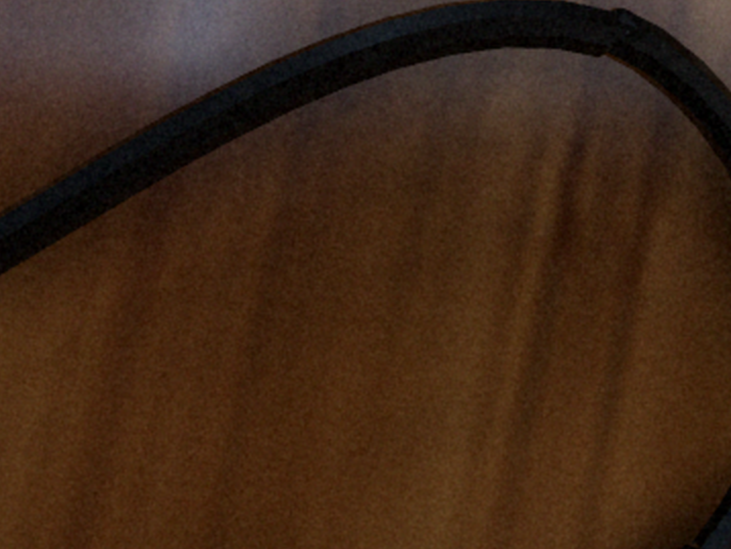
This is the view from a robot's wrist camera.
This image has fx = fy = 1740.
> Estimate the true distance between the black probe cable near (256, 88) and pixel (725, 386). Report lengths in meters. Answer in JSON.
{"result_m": 0.05}
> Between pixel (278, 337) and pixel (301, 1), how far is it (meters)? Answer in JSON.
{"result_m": 0.03}
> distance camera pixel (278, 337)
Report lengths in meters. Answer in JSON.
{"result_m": 0.14}
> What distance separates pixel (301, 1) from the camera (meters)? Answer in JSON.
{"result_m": 0.14}
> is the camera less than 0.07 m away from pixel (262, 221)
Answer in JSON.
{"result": false}
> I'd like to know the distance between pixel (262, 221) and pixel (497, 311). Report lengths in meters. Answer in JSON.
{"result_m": 0.02}
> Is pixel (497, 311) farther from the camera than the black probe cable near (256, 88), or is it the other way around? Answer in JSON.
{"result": "pixel (497, 311)"}
